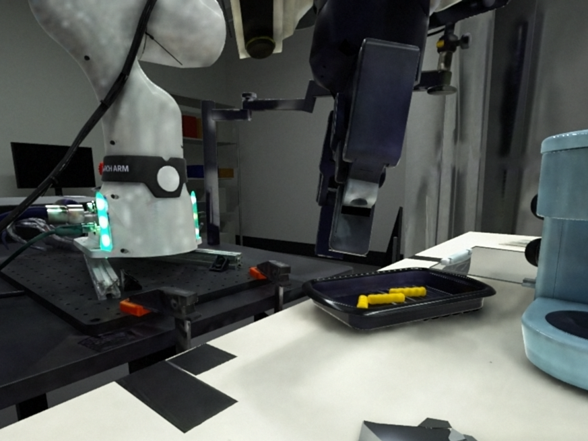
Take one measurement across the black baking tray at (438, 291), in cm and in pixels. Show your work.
Actual span ~ 23.5 cm
Edge pixels: (318, 306), (490, 286)
Span in the image = sqrt((490 - 318)**2 + (306 - 286)**2) = 173 px
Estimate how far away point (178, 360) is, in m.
0.360
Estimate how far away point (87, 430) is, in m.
0.260
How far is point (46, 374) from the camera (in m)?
0.320
